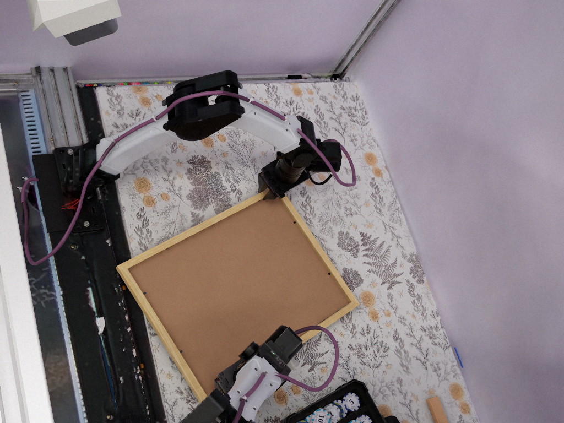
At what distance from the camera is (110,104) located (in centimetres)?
168.8

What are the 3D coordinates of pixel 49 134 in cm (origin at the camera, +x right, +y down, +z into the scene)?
(-50.7, -16.8, 160.5)

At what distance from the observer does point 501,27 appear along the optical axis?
1.507 metres

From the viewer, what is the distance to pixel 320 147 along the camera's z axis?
152.3 centimetres

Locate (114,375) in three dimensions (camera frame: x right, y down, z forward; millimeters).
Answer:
(-323, 317, 1427)

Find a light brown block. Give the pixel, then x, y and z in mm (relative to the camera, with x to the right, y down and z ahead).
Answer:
(434, 410), at (340, 441, 1638)

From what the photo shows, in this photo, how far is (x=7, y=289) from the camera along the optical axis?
17.17 inches

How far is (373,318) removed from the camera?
1701mm

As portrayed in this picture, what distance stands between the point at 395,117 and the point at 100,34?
134.6 cm

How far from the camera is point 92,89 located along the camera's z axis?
170.3cm

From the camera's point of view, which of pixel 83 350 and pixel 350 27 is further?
pixel 350 27

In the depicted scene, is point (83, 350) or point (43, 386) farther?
point (83, 350)

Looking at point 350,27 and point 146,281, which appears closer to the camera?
point 146,281

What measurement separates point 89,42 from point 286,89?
51.8 cm

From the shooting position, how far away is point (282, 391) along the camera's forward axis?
5.058ft

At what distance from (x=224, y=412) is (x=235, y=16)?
38.96 inches

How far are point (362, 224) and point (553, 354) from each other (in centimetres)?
54.0

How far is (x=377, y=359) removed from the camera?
165.8 cm
